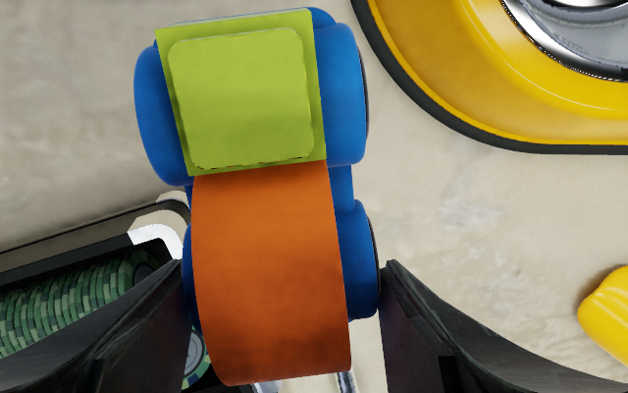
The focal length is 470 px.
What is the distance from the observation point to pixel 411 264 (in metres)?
0.247

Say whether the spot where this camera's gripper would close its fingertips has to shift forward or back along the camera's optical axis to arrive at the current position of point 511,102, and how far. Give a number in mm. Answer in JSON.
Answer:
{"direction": "forward", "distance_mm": 40}

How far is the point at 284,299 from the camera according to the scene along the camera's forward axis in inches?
3.94

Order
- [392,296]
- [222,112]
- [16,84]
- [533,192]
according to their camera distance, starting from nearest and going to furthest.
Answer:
[222,112] < [392,296] < [16,84] < [533,192]

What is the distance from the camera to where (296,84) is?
0.095 metres

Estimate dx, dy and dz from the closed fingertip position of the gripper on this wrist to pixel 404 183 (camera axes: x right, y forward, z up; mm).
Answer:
(53, 88, 25)

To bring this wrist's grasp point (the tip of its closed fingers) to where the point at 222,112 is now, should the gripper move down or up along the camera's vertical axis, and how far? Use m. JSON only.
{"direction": "up", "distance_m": 0.036}

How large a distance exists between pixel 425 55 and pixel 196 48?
120 millimetres

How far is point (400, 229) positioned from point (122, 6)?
0.162m

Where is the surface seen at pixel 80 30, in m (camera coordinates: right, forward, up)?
(-0.097, 0.195, 0.069)

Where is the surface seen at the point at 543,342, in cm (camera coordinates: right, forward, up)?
(13.3, 27.2, -8.5)

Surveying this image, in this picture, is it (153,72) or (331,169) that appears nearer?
(153,72)

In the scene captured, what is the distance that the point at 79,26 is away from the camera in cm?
19.4

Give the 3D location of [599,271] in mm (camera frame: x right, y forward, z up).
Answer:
(155, 255, -41)

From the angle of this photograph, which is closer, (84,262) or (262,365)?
(262,365)

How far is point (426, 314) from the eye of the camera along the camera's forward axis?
0.325 feet

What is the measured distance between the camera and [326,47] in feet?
0.355

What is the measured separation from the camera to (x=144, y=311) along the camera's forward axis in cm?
10.6

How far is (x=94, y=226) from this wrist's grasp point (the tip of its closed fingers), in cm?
11.9

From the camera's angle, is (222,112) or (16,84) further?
(16,84)

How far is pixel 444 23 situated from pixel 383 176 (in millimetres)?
81

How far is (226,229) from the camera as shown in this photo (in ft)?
0.335

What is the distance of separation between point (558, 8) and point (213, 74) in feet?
0.553

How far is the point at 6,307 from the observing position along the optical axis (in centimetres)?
20.5

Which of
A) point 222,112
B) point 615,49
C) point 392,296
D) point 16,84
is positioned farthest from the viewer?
point 16,84

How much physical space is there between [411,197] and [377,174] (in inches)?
0.86

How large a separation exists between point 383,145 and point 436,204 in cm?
4.2
